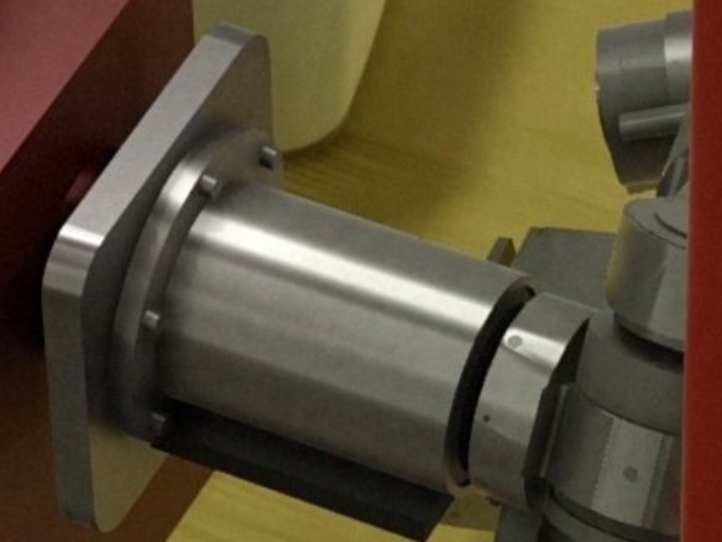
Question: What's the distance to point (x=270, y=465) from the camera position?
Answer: 2.25 metres

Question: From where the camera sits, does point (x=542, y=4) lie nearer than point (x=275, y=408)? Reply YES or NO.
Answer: NO

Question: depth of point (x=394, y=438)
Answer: 2.21 metres

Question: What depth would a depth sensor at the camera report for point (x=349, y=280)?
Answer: 2.21 metres

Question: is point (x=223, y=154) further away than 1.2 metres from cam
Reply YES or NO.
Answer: YES

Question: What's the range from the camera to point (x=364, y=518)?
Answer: 2.25 metres

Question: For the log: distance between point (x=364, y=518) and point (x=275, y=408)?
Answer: 0.05 metres

